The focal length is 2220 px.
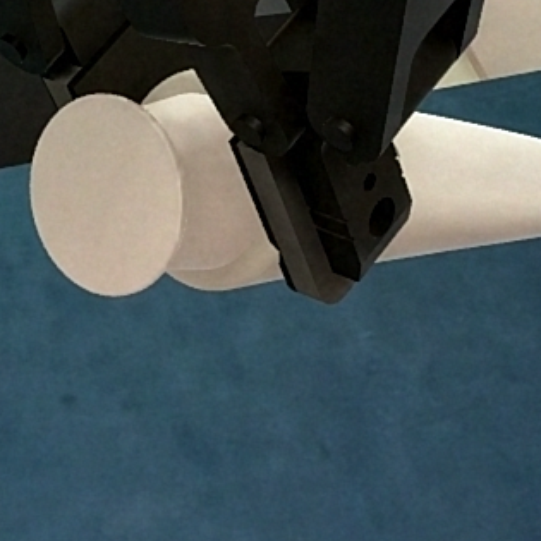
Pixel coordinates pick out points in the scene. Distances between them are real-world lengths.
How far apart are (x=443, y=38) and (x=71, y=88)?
0.220 feet

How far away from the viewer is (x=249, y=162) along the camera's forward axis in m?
0.321

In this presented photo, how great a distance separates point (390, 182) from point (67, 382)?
32.4 centimetres

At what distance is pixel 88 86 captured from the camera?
340 millimetres

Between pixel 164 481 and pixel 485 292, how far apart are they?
12.1 cm

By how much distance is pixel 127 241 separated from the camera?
0.323 meters

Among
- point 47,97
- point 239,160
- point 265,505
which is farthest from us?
point 47,97

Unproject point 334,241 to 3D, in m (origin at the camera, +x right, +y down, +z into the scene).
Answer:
(0.010, -0.004, 0.333)

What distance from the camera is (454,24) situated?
0.298 metres

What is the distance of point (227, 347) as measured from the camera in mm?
655

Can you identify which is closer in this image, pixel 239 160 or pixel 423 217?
pixel 239 160

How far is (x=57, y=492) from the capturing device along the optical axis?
61.8 cm

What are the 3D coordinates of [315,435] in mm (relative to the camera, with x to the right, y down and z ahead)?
(13, 47, 636)

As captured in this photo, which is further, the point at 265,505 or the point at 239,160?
the point at 265,505

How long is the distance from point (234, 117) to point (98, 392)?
338 millimetres

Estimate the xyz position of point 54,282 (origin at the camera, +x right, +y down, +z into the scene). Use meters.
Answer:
(-0.065, 0.004, 0.668)

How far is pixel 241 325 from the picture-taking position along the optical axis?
2.170 ft

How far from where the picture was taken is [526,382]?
0.653 metres

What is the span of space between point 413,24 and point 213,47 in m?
0.038

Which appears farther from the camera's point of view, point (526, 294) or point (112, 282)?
point (526, 294)

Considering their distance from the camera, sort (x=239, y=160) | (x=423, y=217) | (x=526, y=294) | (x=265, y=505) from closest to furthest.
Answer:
(x=239, y=160)
(x=423, y=217)
(x=265, y=505)
(x=526, y=294)

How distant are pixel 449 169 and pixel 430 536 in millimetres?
265

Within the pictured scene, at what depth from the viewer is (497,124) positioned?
72.5cm
